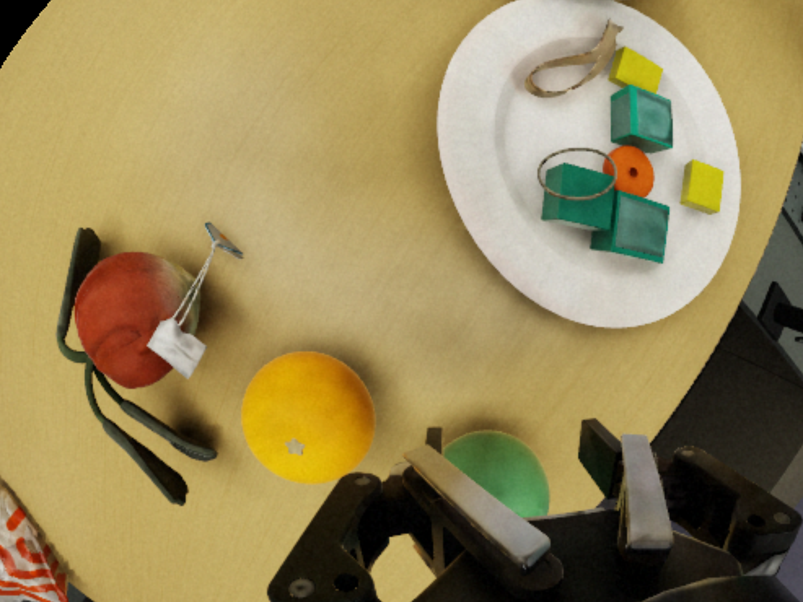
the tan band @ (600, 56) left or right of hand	right
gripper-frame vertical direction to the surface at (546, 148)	up
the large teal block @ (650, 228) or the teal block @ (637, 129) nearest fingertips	the large teal block
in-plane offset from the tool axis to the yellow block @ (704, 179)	right 14.3 centimeters and up 15.0 centimeters
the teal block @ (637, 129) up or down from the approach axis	up
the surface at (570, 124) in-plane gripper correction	right 4.7 centimeters and up 17.4 centimeters
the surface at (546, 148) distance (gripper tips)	16.6 centimeters
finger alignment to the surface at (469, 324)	left 1.6 centimeters and up 4.6 centimeters
